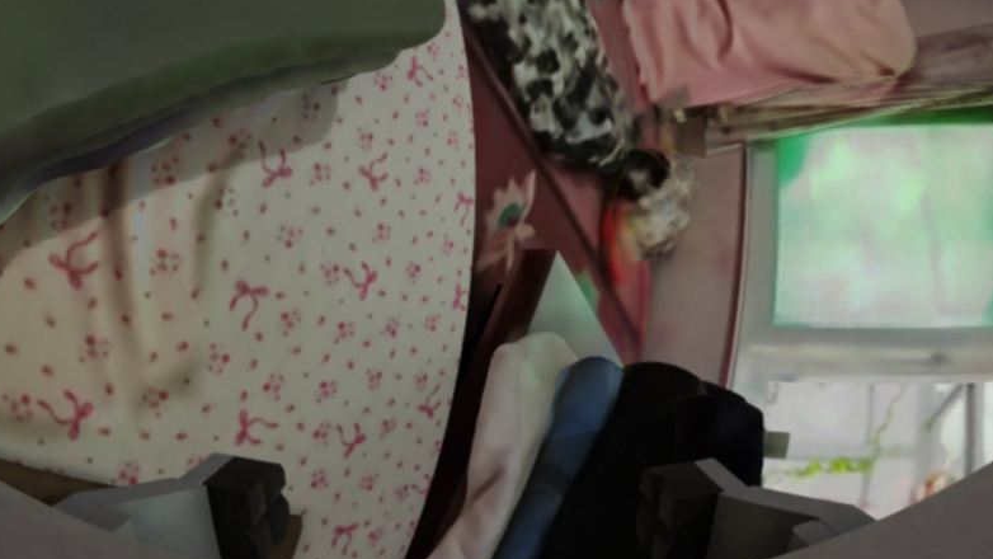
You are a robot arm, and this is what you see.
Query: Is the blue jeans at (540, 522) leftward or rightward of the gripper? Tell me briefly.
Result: Right for the blue jeans.
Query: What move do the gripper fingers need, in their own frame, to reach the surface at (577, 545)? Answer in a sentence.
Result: Head 79 millimetres right, 175 millimetres down and 230 millimetres forward.
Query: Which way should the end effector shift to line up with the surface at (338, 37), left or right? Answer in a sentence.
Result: The answer is left.
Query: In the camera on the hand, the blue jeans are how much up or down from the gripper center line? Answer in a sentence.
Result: You need 168 millimetres down.
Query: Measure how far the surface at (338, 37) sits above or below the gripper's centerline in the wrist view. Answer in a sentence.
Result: You need 140 millimetres up.
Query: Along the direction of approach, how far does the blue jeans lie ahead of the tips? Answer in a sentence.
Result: It's 258 millimetres.
